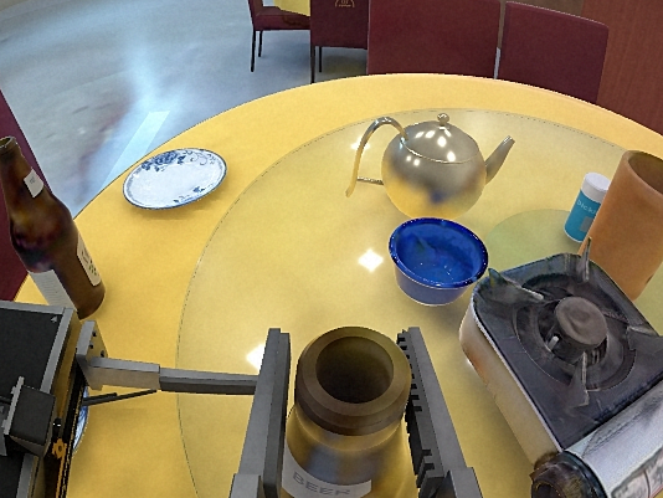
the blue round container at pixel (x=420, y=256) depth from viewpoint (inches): 18.3
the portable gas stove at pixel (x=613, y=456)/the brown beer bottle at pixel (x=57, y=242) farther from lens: brown beer bottle
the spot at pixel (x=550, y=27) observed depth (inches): 44.3
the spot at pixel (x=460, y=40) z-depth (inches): 45.7
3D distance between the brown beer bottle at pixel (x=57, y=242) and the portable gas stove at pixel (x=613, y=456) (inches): 19.8
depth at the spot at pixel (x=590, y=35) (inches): 44.5
